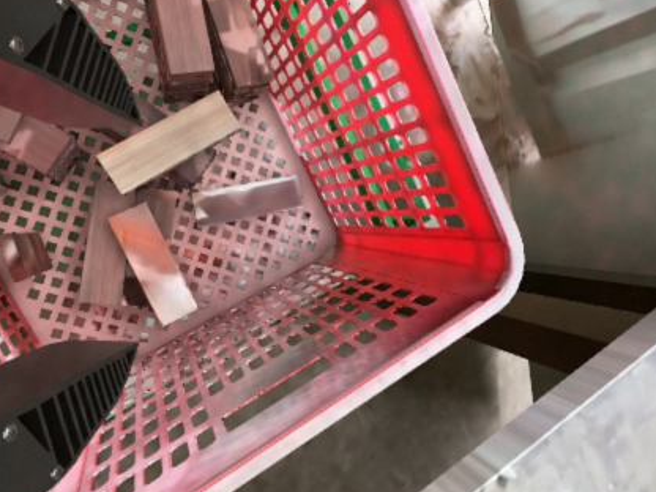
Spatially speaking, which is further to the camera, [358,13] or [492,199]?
[358,13]

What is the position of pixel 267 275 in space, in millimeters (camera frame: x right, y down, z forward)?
(-84, 40, 742)

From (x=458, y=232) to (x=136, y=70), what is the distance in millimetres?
472

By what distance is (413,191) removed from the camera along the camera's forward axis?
19.51 inches

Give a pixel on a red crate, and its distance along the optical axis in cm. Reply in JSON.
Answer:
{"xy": [473, 284], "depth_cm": 43.1}

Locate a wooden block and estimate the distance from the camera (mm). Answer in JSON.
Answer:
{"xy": [152, 267], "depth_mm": 645}

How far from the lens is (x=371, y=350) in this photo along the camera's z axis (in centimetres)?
40.7

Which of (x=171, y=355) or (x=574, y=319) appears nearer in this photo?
(x=574, y=319)

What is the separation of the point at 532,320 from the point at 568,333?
0.051 m

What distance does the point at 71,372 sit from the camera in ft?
0.460

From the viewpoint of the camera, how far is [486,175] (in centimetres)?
39.3

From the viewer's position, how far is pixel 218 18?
0.583m

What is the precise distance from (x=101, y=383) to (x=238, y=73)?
1.655ft

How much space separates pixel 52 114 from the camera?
0.152 meters

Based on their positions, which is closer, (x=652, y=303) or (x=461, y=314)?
(x=461, y=314)

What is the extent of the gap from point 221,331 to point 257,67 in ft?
1.029

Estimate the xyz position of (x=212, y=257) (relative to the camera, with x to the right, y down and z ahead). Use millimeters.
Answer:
(-156, 15, 716)

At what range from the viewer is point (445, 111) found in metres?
0.389

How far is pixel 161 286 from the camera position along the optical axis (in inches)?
25.56
